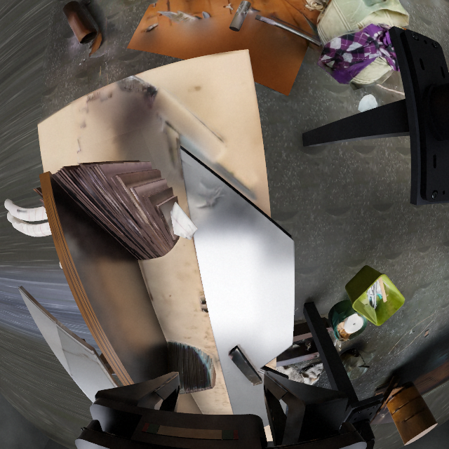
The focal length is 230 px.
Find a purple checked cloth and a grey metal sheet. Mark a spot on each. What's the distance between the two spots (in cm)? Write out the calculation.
Purple checked cloth: at (369, 43), depth ~ 34.7 cm
Grey metal sheet: at (259, 280), depth ~ 21.5 cm
Gap in the image plane ~ 59.5 cm
Depth gap = 34.7 - 21.5 = 13.2 cm
Total distance = sqrt(gap in the image plane**2 + depth gap**2) = sqrt(59.5**2 + 13.2**2) = 60.9 cm
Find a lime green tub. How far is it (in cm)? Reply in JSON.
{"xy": [367, 300], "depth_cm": 79.3}
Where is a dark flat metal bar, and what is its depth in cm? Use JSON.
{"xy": [254, 376], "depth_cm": 25.0}
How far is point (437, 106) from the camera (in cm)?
12.8
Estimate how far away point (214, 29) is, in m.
0.54
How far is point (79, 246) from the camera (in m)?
0.14
